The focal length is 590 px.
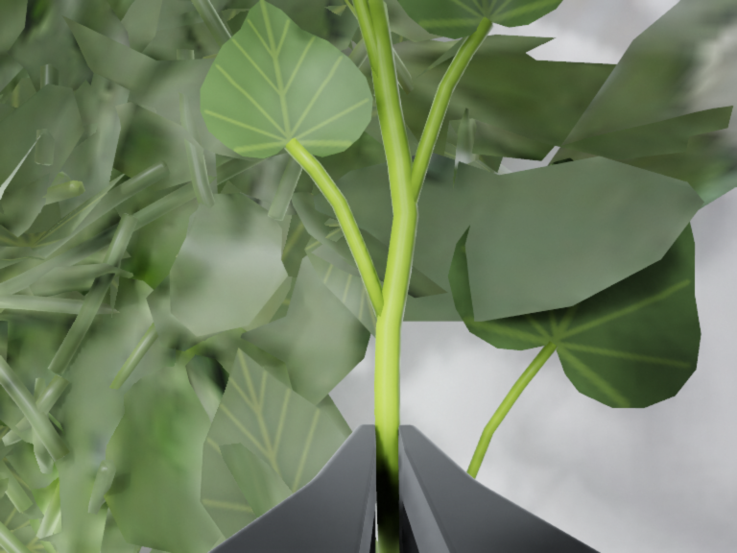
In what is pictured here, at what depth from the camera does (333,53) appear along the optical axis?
4.40 inches

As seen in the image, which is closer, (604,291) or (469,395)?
(604,291)

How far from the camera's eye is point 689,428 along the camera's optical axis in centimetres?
23.1

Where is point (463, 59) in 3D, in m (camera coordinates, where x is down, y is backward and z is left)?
(-0.041, -0.112, -0.018)

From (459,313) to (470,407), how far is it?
3.24 inches

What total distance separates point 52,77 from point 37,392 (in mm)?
104

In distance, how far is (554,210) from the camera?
0.487 ft

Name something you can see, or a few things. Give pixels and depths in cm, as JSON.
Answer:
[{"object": "green leaf", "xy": [656, 315], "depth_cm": 16.4}, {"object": "green sprig", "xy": [323, 99], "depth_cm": 11.0}]

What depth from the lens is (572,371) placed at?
16.5 cm

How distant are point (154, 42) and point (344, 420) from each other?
14.7cm

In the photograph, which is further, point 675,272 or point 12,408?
point 12,408

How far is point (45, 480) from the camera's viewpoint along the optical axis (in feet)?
0.720

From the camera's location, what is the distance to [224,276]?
6.82 inches

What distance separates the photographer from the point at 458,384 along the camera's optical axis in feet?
0.771

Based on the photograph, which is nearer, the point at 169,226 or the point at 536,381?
the point at 169,226

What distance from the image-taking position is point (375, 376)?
0.108 meters

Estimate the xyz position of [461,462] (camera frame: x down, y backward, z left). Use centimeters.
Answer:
(7.3, -23.2, -3.6)
